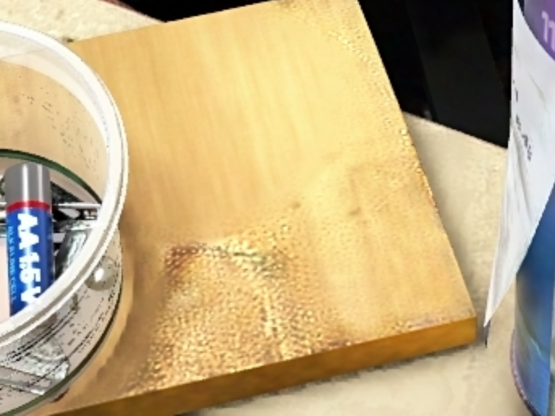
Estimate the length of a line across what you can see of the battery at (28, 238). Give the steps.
Physical size: about 1.4 cm
Edges: (6, 239), (53, 238)
Apparent size = sqrt((53 - 6)^2 + (239 - 238)^2) = 47 px
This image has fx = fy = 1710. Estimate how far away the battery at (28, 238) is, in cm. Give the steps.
Distance from the camera = focal length * physical size / apparent size = 1710 * 1.4 / 47 = 50.9 cm
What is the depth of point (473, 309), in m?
0.50
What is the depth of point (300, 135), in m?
0.55
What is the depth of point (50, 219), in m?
0.51
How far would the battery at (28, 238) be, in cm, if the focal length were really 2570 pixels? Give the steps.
Distance from the camera = focal length * physical size / apparent size = 2570 * 1.4 / 47 = 76.6 cm
